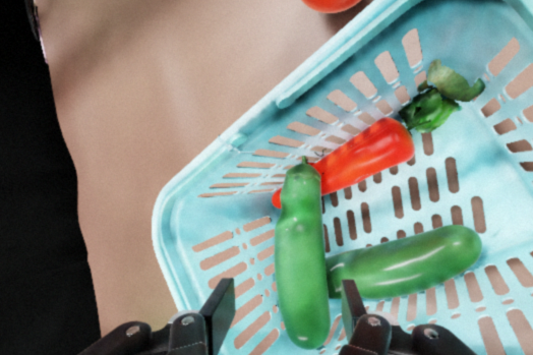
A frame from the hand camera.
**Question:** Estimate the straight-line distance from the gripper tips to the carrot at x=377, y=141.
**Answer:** roughly 14.4 centimeters

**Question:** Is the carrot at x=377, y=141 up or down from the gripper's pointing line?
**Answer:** up

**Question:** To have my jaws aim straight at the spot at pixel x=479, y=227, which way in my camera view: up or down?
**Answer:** up

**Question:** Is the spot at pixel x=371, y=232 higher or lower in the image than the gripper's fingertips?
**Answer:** higher

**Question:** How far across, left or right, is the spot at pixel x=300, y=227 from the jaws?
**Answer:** 0.6 centimeters to the right

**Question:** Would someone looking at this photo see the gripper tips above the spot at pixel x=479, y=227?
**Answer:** no

